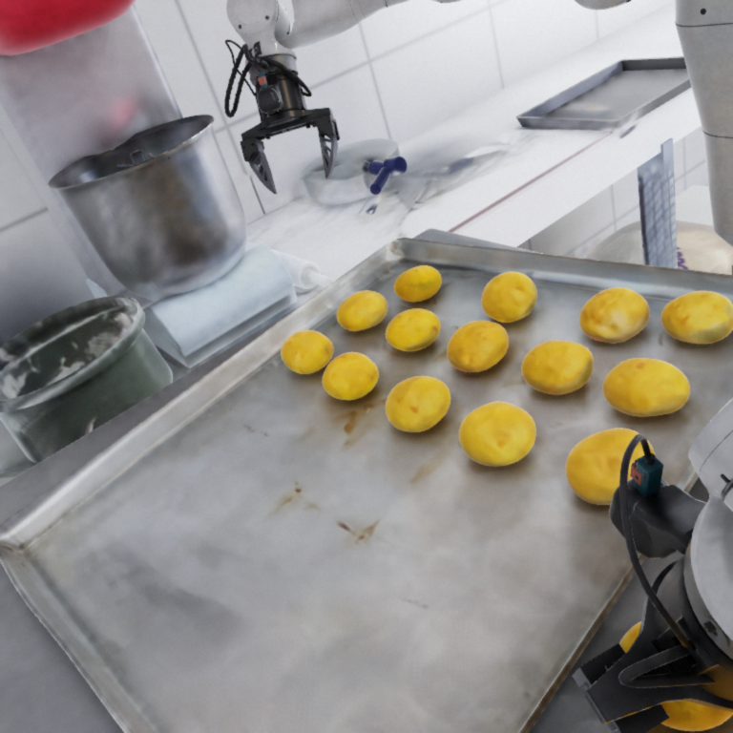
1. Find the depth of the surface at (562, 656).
459 mm or so.
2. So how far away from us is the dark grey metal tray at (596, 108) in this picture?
Looks like 1722 mm.
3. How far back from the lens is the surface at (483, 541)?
The camera is 559 mm from the surface at (483, 541).
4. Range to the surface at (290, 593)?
That's 574 mm.
